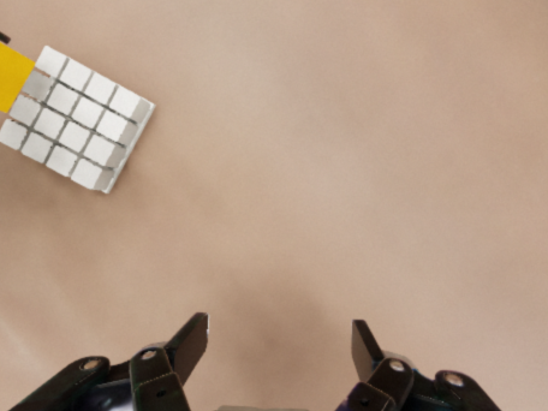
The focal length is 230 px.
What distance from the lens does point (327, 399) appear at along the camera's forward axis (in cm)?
29.8

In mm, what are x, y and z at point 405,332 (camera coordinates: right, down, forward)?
(178, 169, 287)

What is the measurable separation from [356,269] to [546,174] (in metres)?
0.28

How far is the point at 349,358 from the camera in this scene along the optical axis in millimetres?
295

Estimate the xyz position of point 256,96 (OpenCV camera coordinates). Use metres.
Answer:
(-0.018, -0.139, 0.303)

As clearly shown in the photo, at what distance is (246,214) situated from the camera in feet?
1.00

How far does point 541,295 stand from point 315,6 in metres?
0.48

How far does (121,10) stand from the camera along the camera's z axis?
0.32 m

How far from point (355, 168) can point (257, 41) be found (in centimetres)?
20.5

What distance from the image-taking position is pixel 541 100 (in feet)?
0.88

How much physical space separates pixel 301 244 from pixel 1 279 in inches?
15.19

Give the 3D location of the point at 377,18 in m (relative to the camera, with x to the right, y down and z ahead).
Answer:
(0.138, -0.240, 0.286)

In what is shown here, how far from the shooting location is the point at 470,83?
0.904ft

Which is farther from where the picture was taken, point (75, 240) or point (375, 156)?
point (75, 240)

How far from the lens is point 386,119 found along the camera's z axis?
0.29m

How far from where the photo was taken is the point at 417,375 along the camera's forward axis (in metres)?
0.09

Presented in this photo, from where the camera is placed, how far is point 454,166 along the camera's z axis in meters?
0.28

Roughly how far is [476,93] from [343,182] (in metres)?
0.21

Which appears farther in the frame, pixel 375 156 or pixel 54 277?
pixel 54 277

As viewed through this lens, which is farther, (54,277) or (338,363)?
(54,277)

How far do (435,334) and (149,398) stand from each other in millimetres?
351
